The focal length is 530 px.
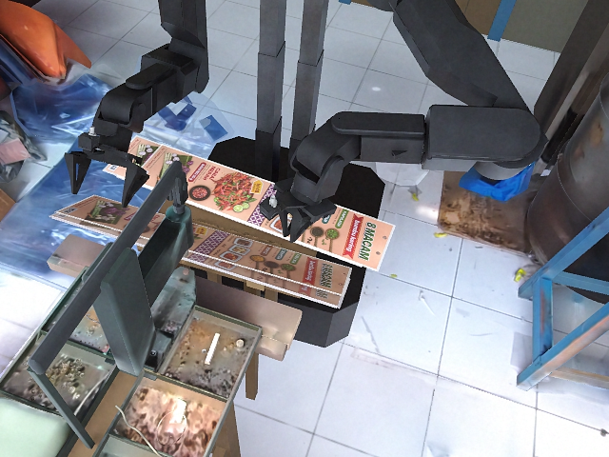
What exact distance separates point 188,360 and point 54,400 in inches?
10.34

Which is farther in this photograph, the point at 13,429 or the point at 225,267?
the point at 225,267

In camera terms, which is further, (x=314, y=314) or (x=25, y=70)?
(x=25, y=70)

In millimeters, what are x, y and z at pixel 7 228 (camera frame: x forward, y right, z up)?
(1782, -1009, -2)

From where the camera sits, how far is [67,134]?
6.866ft

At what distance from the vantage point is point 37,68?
7.379ft

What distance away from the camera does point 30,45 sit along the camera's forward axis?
2.287 metres

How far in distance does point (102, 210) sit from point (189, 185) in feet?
0.626

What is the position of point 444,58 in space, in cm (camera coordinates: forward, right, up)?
(83.8, 22.4, 27.1)

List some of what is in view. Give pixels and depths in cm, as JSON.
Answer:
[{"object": "dark green metal press", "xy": [150, 282], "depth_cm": 77.3}, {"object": "blue wooden stool", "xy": [542, 342], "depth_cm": 156.2}]

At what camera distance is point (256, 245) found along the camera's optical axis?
1054mm

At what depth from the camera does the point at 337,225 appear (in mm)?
1106

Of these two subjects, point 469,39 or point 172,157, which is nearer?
point 469,39

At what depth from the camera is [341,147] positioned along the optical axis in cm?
83.8

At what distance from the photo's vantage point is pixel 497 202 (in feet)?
6.885

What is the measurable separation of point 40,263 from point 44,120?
67.9 cm

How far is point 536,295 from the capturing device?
66.35 inches

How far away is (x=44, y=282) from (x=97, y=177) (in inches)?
17.17
